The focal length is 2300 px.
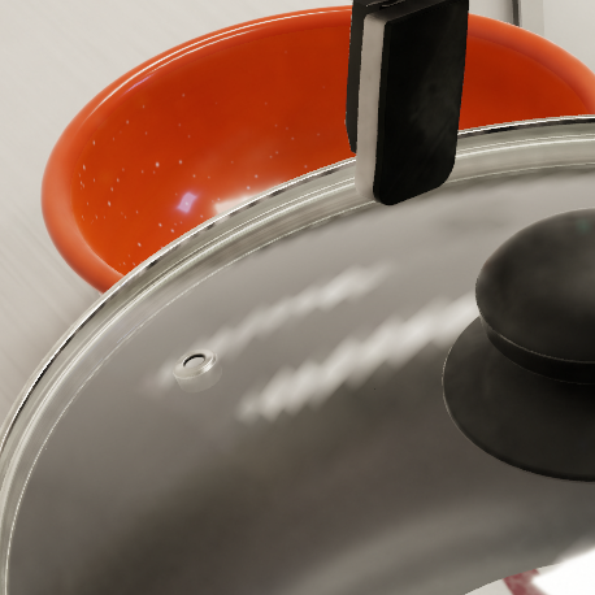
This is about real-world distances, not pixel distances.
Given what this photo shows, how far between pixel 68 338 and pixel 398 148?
0.102 metres

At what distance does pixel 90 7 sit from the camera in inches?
33.47

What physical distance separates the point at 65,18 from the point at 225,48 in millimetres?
161

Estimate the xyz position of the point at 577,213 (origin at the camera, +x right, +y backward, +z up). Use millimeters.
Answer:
(52, -424, 15)

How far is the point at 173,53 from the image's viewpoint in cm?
69.3

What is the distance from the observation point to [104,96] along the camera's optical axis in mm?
677

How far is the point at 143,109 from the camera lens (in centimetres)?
68.7

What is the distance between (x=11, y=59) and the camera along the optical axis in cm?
82.5

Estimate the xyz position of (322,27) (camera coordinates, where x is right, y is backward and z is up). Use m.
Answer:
(0.008, -0.703, 0.082)

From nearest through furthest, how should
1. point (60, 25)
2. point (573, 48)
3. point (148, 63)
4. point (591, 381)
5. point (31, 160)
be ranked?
point (591, 381) → point (148, 63) → point (31, 160) → point (60, 25) → point (573, 48)

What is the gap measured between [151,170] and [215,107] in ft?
0.098

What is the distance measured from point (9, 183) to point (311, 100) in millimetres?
112

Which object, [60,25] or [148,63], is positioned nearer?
[148,63]

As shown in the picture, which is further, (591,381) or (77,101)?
(77,101)

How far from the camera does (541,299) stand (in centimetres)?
40.5

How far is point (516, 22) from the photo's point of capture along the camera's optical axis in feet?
7.018

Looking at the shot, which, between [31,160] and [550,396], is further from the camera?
[31,160]

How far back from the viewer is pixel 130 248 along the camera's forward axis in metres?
0.677

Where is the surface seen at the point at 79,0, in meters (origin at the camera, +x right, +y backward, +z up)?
(-0.081, -0.855, 0.110)

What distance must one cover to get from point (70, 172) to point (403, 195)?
0.785 ft

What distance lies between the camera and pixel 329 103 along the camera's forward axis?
2.337 ft

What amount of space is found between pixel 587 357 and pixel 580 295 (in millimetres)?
12

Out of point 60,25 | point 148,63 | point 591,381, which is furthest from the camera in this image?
point 60,25
